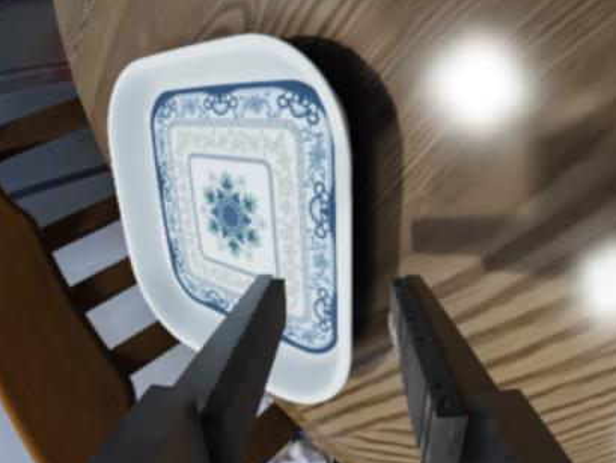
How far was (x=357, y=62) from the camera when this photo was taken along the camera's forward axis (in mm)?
126

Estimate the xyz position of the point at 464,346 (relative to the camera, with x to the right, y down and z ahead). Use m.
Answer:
(0.024, 0.018, 0.058)

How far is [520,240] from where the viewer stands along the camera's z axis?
112mm

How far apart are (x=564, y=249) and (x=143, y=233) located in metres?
0.205

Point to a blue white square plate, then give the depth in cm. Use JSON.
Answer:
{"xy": [231, 141], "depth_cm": 16.6}

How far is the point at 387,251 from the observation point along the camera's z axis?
14.3 cm

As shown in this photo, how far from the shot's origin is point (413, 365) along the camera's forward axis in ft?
0.194

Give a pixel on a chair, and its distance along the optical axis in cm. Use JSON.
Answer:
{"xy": [27, 373], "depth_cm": 24.2}

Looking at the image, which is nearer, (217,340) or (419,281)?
(217,340)

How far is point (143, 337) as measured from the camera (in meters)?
0.299

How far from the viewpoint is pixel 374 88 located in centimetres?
12.6

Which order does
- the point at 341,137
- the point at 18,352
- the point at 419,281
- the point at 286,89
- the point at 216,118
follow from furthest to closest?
1. the point at 18,352
2. the point at 216,118
3. the point at 286,89
4. the point at 341,137
5. the point at 419,281

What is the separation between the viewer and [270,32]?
143 millimetres

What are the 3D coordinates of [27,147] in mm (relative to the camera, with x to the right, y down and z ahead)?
(-284, -87, 336)

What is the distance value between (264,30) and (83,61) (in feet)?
0.596

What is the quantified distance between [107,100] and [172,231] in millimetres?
104

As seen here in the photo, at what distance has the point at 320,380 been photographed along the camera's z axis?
0.163m

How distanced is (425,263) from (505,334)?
0.124 feet

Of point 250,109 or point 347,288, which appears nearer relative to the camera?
point 347,288
